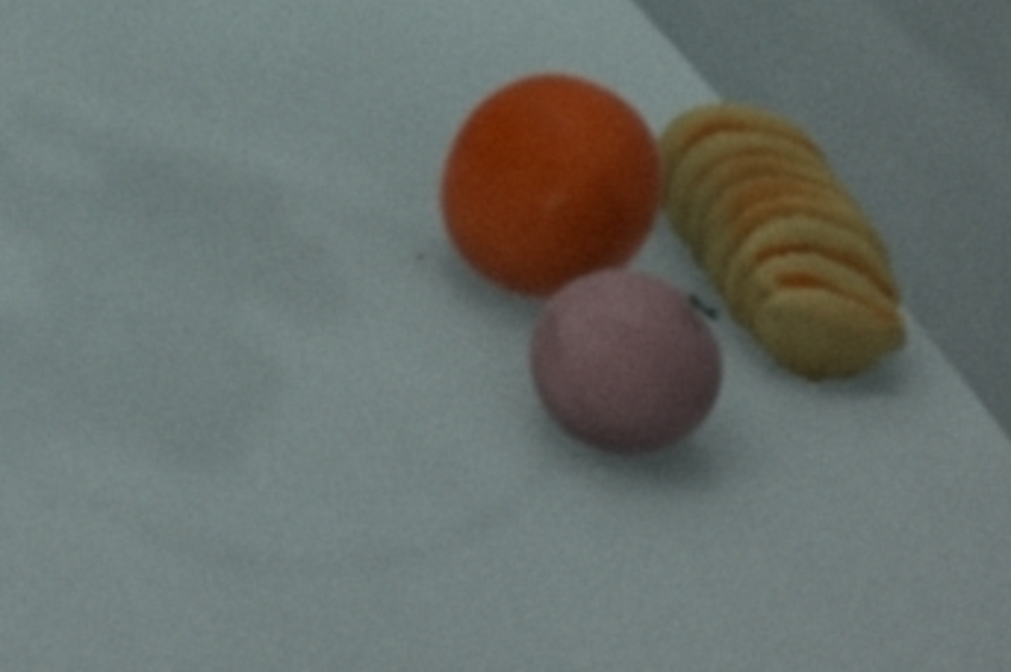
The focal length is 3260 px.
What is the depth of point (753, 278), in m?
1.135
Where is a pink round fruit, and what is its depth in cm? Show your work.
Position in the image: (605, 331)
Endpoints: (528, 362), (722, 362)
Size in the image = 722 - 528 = 194 px
Actual size ~ 6.1 cm
Depth = focal length * actual size / size in the image = 3260 * 6.1 / 194 = 102.5 cm
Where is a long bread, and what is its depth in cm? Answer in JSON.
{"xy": [788, 237], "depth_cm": 114.0}
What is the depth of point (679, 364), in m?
1.029
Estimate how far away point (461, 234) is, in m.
1.120
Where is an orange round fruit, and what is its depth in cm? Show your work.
Position in the image: (593, 187)
Endpoints: (501, 288), (602, 85)
Size in the image = sqrt((602 - 501)**2 + (288 - 85)**2) = 227 px
Actual size ~ 7.8 cm
Depth = focal length * actual size / size in the image = 3260 * 7.8 / 227 = 112.0 cm
